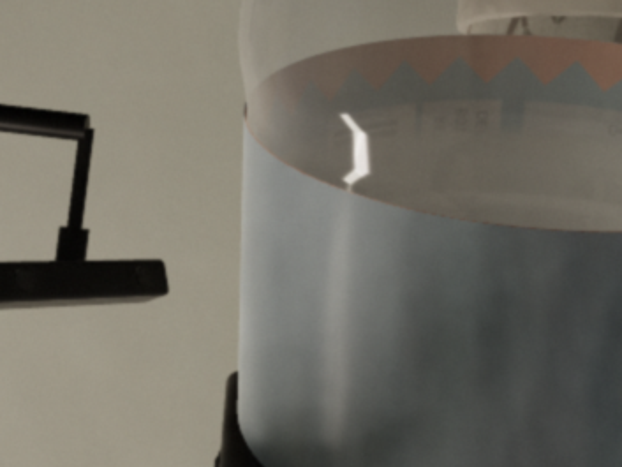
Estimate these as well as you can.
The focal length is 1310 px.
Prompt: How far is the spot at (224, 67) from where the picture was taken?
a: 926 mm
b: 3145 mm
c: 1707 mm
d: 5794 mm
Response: c: 1707 mm

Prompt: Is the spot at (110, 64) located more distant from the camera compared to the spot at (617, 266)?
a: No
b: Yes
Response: b: Yes

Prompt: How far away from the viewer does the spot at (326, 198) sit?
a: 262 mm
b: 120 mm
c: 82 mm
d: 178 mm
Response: b: 120 mm

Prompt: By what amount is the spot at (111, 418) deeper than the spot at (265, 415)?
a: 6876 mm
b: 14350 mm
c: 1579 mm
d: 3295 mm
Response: c: 1579 mm

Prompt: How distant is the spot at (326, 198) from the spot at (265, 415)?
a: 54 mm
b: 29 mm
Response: b: 29 mm

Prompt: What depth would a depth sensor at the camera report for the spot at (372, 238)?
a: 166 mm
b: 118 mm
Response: b: 118 mm

